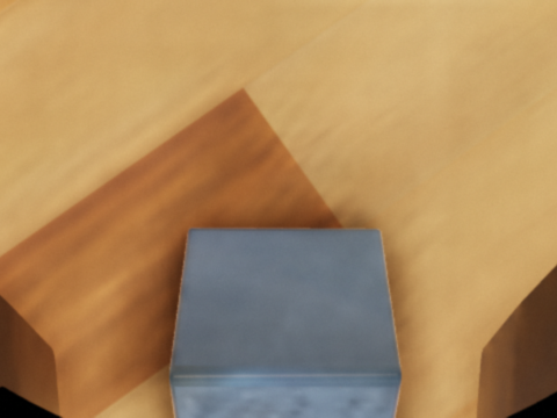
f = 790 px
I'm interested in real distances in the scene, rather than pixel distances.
d(the spot at (483, 254), the spot at (319, 225)): 2.5 centimeters
depth at the spot at (215, 214): 12.1 centimeters
the spot at (57, 280) z-depth: 12.1 centimeters
